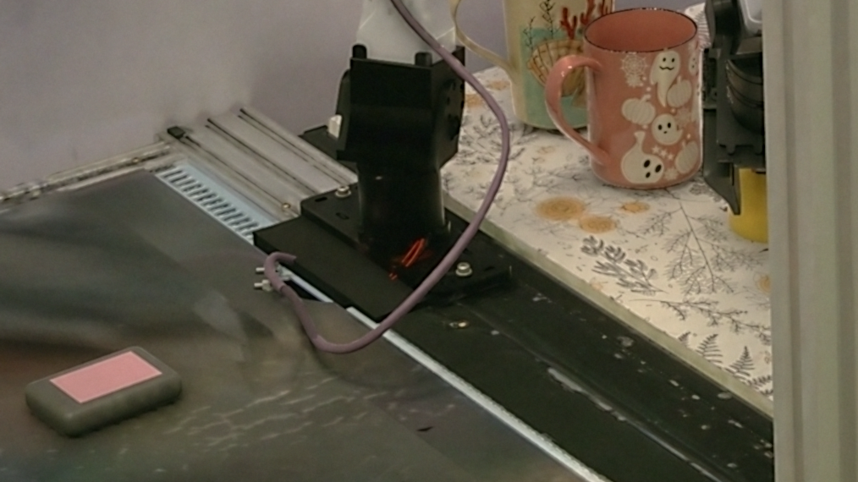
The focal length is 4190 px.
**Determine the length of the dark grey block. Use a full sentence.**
The object referred to as the dark grey block is roughly 10 centimeters long.

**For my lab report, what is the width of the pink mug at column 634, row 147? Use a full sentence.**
The width of the pink mug at column 634, row 147 is 12 centimeters.

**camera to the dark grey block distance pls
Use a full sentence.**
The photo places the dark grey block at a depth of 290 centimeters.

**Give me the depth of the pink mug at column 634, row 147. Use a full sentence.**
The camera is separated from the pink mug at column 634, row 147 by 318 centimeters.

